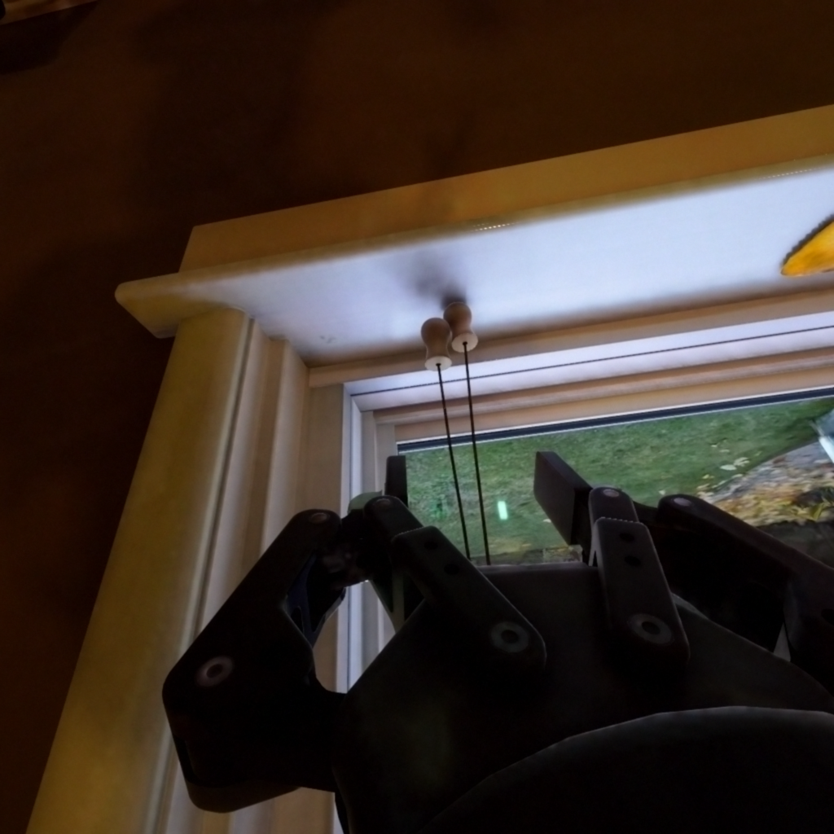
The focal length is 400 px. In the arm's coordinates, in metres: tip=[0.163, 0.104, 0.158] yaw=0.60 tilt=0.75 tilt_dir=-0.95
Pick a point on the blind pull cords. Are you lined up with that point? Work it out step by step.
Blind pull cords: pixel (429, 331)
Going straight down, the gripper lands at: (439, 270)
Offset right in the image ≈ -0.006 m
Offset up in the image ≈ -0.023 m
Image right, in the arm's axes = (cos(yaw), sin(yaw)) = (cos(0.60), sin(0.60)) = (0.825, 0.565)
Image up, in the arm's axes = (-sin(yaw), cos(yaw)) = (-0.565, 0.825)
Move = offset right × image right + offset up × image up = -0.006 × (0.825, 0.565) + (-0.023) × (-0.565, 0.825) = (0.008, -0.022) m
Target = tip + move = (0.163, 0.104) + (0.008, -0.022) = (0.171, 0.082) m
Length of the move = √(0.008² + (-0.022)²) = 0.023 m
Lined up (within 0.02 m)? 0.023 ≥ 0.02, so no
